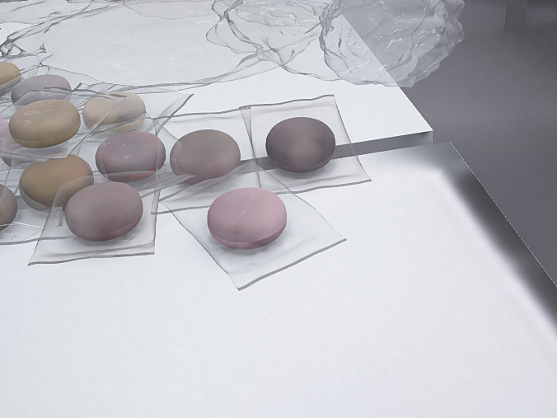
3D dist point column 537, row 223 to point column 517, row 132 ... 0.40 m
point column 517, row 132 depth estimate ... 1.87 m
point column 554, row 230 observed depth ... 1.53 m
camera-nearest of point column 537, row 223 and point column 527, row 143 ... point column 537, row 223
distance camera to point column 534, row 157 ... 1.77 m
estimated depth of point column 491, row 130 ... 1.89 m
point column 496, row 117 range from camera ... 1.95 m
